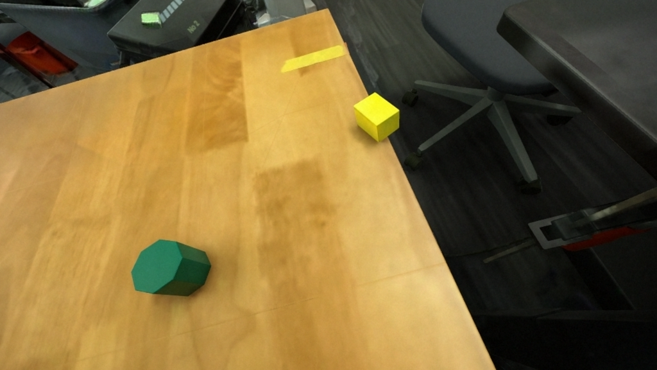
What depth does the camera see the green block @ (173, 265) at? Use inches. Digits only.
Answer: 6.8
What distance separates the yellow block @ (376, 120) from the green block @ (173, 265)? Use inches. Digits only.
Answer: 8.0
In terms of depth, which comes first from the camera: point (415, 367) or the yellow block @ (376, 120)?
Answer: point (415, 367)
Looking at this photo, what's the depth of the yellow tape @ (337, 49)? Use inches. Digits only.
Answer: 12.7
